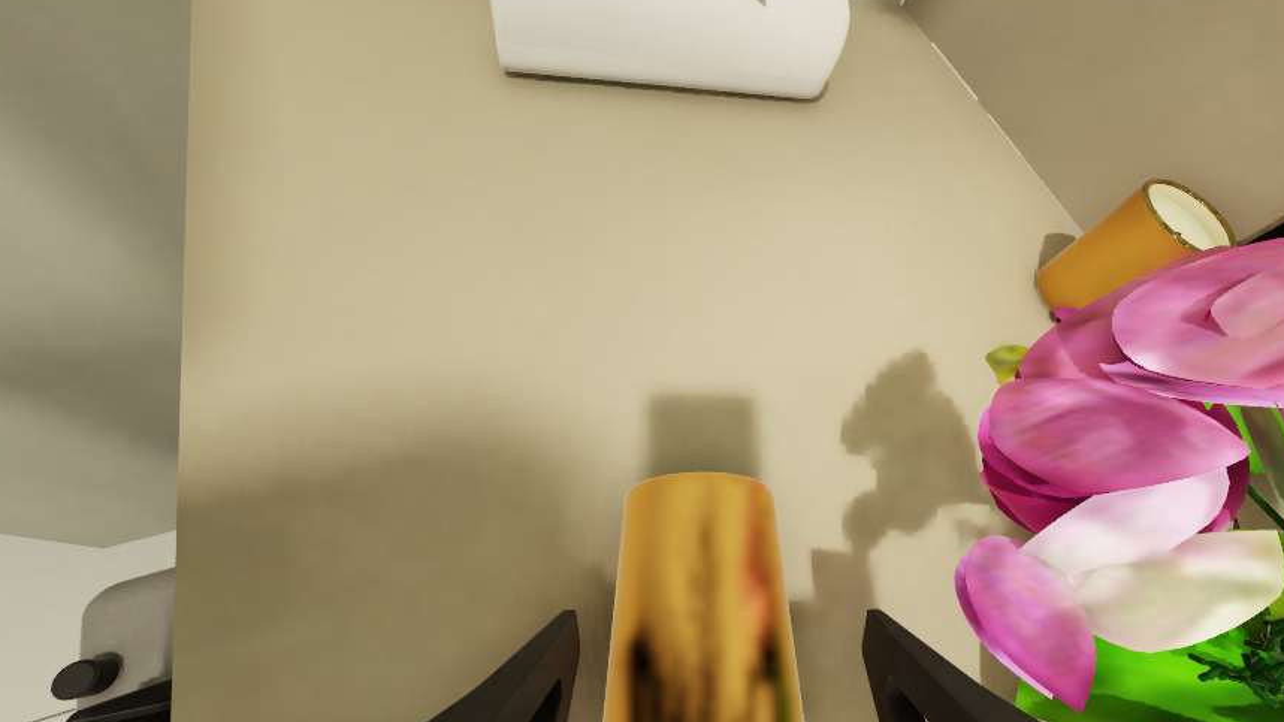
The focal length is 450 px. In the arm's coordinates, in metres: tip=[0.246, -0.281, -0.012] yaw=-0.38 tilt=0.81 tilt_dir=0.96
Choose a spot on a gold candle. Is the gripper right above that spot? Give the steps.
Gold candle: pixel (688, 546)
Spot straight below the gripper: (688, 625)
Error right in the picture ≈ -0.011 m
Error up in the picture ≈ 0.018 m
Picture right, in the arm's axes = (cos(yaw), sin(yaw)) = (cos(-0.38), sin(-0.38)) = (0.929, -0.371)
Picture up, in the arm's axes = (-sin(yaw), cos(yaw)) = (0.371, 0.929)
Move = error right × picture right + error up × picture up = -0.011 × (0.929, -0.371) + 0.018 × (0.371, 0.929) = (-0.004, 0.021) m
Target = tip + move = (0.246, -0.281) + (-0.004, 0.021) = (0.242, -0.260) m
Distance to move = √((-0.004)² + 0.021²) = 0.021 m
Lined up (within 0.02 m)? 0.021 ≥ 0.02, so no
